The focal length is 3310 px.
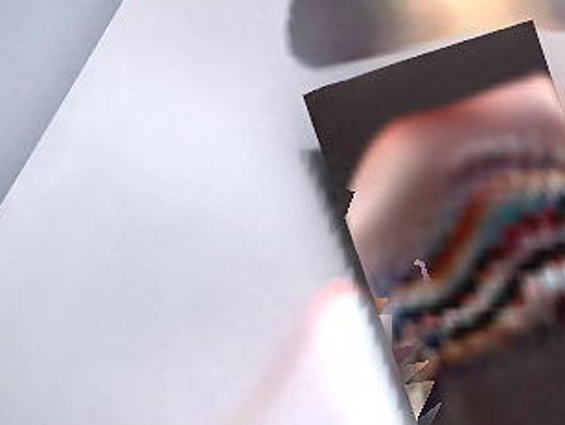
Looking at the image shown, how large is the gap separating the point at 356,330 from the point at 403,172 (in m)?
0.03

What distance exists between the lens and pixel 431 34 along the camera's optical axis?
20.69 inches

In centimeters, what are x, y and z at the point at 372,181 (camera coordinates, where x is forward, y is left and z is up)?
(50.5, -1.4, 0.5)

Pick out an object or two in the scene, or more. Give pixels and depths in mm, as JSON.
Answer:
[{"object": "dark brown flat strip", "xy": [497, 223], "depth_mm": 502}]

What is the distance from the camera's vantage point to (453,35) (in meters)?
0.53

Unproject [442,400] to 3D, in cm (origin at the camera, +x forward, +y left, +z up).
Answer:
(49.2, -2.4, -2.8)

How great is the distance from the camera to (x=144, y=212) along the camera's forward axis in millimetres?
513

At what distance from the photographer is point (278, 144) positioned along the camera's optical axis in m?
0.52

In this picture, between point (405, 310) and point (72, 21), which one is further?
point (72, 21)

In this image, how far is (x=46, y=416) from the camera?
501mm

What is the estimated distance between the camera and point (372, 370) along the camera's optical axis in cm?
50.2

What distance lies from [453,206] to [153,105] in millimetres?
52

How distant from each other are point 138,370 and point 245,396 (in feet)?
0.06

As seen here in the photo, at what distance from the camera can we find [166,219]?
51.3 centimetres

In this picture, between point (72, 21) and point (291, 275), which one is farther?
point (72, 21)

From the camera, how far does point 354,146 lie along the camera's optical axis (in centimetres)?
50.6
